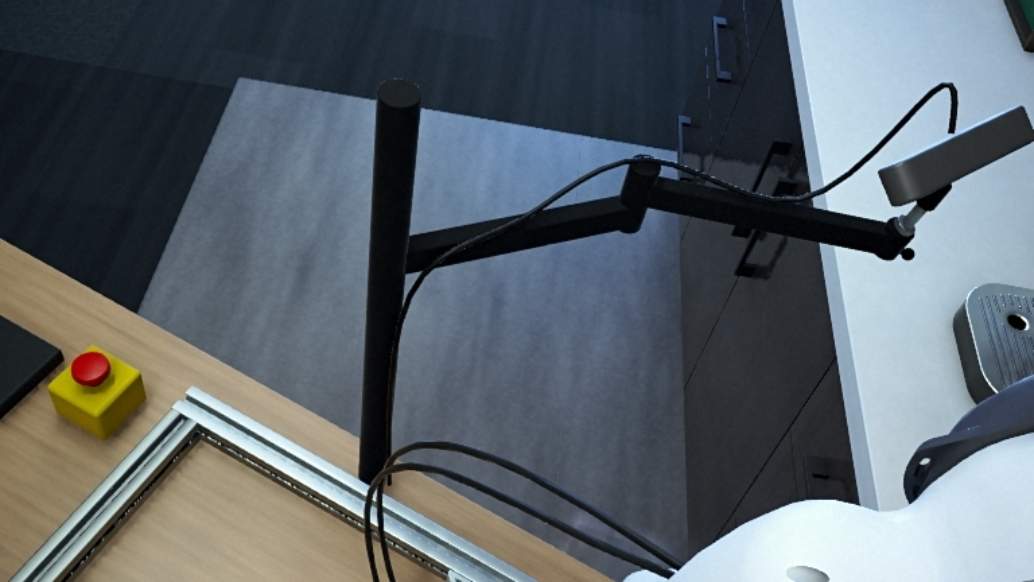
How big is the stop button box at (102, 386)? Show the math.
Physical size ≈ 8.6 cm
Edges: (69, 420), (125, 363)
Apparent size = sqrt((125 - 69)^2 + (420 - 363)^2) = 80 px
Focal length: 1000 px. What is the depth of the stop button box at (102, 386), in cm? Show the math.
Distance from the camera = focal length * physical size / apparent size = 1000 * 8.6 / 80 = 107.5 cm
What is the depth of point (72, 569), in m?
0.990
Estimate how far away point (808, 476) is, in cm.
123.6
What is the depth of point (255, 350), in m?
2.113
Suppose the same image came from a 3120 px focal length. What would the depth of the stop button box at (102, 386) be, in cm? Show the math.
Distance from the camera = focal length * physical size / apparent size = 3120 * 8.6 / 80 = 335.4 cm
